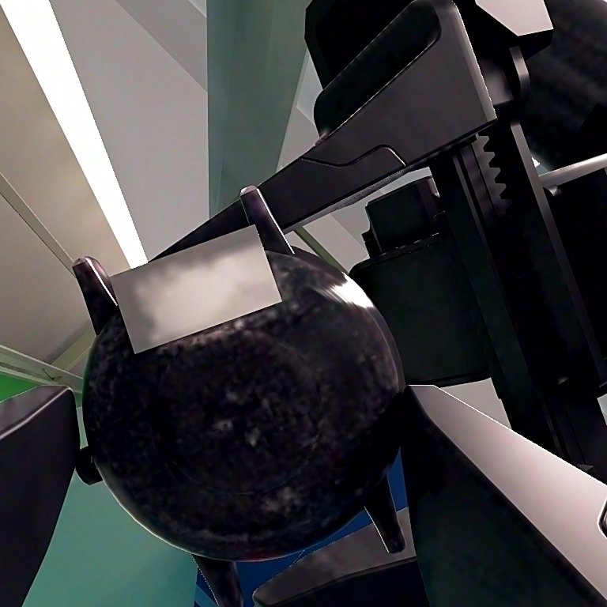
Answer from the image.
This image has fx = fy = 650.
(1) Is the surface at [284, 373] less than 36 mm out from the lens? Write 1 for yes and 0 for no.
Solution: 0
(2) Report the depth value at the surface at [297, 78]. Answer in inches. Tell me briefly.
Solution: Measured from the camera, the surface at [297, 78] is 50.2 in away.
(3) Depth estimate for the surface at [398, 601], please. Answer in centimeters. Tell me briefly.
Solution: The surface at [398, 601] lies at roughly 12.3 cm from the camera.
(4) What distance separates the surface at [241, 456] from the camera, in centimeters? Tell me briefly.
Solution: The surface at [241, 456] lies at roughly 8.5 cm from the camera.
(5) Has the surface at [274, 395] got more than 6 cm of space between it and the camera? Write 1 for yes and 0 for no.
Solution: 1
